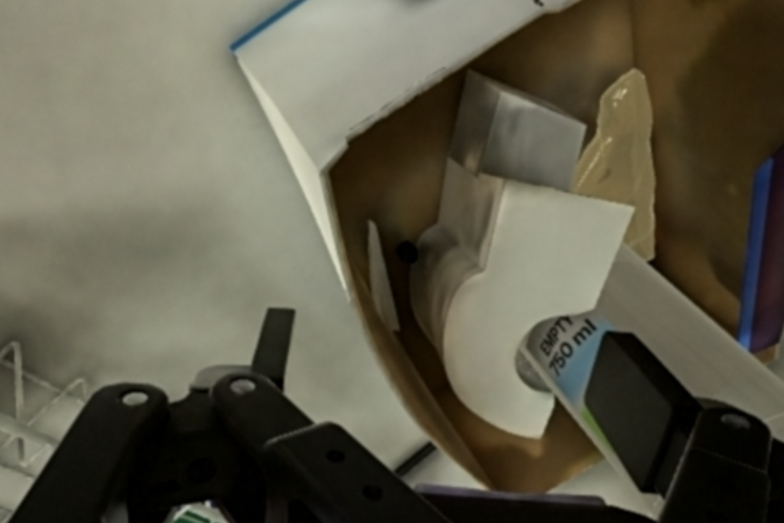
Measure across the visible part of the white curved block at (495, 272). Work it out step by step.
True size ≈ 15.9 cm
Edge pixels: (450, 384), (563, 110)
Apparent size = √((563 - 450)² + (384 - 110)²) = 296 px
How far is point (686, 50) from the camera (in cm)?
32.7
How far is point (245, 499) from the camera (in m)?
0.122
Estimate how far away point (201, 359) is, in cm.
40.9
